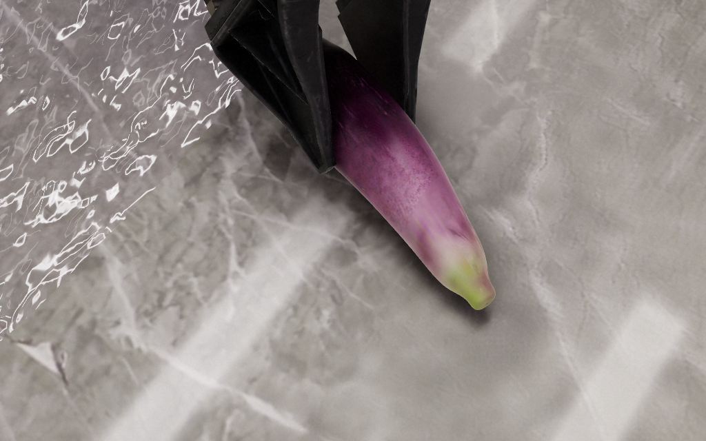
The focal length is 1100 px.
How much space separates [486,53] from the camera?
58.9 centimetres

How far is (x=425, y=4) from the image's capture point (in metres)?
0.502

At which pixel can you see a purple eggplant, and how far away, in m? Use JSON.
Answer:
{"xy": [362, 158], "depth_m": 0.503}

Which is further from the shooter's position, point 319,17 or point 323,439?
point 319,17

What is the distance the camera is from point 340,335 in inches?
19.60

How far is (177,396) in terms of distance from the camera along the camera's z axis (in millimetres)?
484

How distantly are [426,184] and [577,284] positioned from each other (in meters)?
0.085

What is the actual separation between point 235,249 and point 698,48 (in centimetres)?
26.8

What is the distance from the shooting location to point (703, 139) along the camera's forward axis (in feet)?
1.807

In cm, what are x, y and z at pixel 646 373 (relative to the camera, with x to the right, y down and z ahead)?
(12.8, 6.7, 48.1)

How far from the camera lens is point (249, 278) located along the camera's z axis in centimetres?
51.7

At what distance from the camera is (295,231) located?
53.0 cm

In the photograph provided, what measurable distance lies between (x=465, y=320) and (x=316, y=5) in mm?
155

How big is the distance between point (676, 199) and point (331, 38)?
0.202 m

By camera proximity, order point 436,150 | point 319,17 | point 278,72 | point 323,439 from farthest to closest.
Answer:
point 319,17 > point 436,150 > point 278,72 > point 323,439

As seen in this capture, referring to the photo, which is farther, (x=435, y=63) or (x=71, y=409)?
(x=435, y=63)

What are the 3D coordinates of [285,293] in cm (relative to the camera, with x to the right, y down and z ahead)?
(-3.1, 3.4, 51.1)

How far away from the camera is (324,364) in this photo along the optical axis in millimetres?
490
